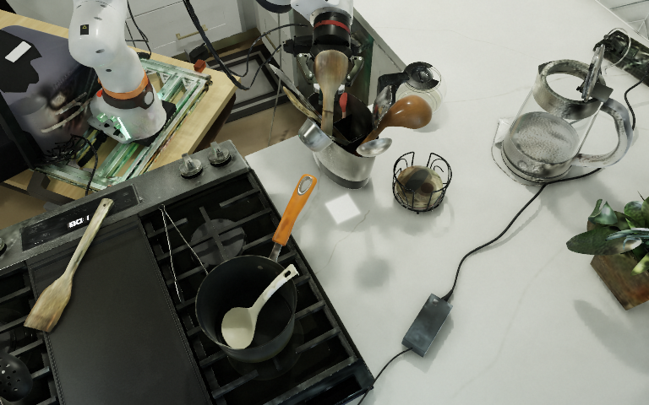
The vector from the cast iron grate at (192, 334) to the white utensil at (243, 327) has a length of 9.7 centimeters.
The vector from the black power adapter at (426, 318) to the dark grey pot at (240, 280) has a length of 35.5 centimeters.
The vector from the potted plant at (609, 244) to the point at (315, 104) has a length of 65.5 centimeters.
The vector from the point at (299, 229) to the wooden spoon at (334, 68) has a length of 36.0 centimeters.
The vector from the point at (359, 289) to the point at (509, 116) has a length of 60.3 centimeters.
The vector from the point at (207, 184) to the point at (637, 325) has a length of 91.2 centimeters.
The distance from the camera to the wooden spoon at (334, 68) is 93.9 centimeters.
